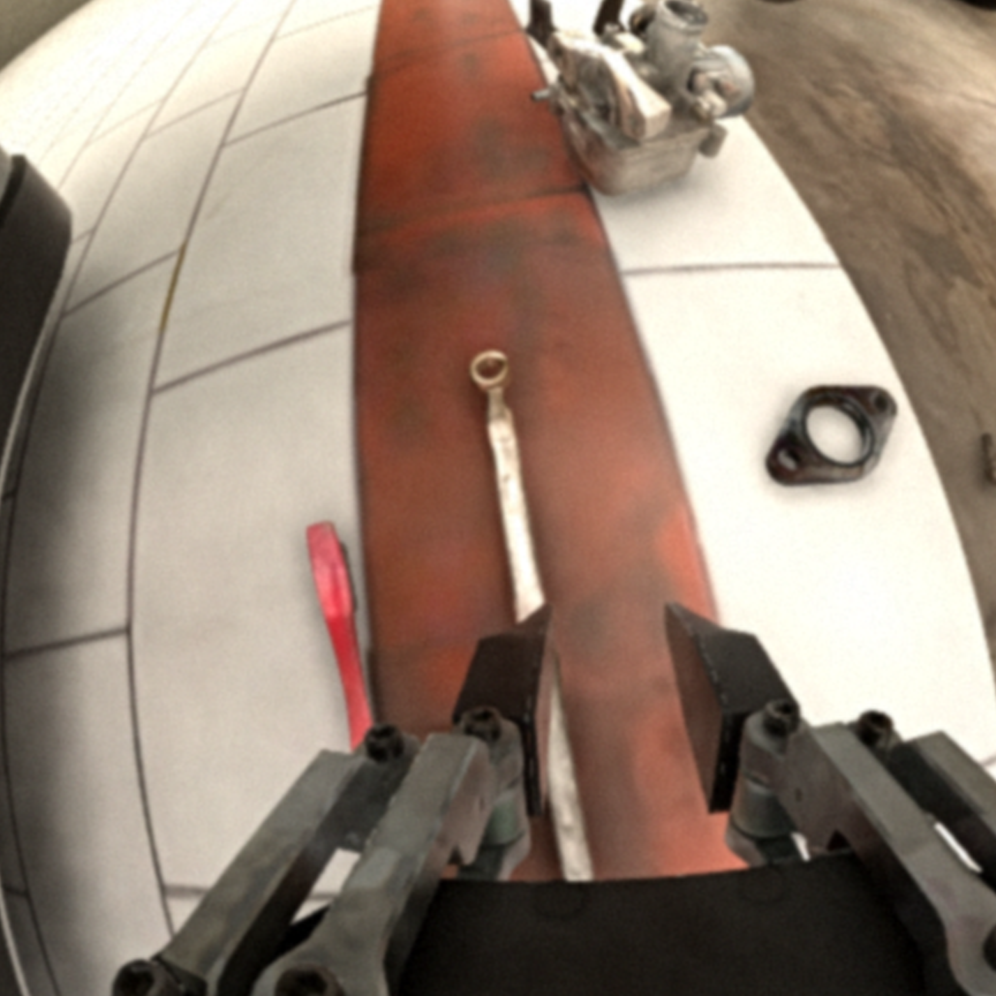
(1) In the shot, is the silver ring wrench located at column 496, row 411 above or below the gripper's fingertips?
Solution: Above.
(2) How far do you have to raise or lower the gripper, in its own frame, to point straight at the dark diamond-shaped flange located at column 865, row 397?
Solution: Up: 56 mm.
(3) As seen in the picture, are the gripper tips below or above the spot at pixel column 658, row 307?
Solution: Below.
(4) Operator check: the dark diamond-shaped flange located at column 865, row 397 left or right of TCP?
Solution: Right.
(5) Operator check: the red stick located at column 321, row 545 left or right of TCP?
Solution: Left.
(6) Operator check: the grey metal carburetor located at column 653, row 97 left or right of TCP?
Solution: Right.
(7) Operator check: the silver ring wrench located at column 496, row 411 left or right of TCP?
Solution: Left.
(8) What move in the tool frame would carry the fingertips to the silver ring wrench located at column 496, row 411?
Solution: Left: 34 mm, up: 46 mm, forward: 49 mm.
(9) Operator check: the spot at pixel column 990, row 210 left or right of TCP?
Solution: Right.
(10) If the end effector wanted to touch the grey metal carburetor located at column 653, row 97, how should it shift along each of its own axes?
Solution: Right: 18 mm, up: 163 mm, forward: 66 mm.
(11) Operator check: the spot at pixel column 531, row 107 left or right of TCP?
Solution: Left.
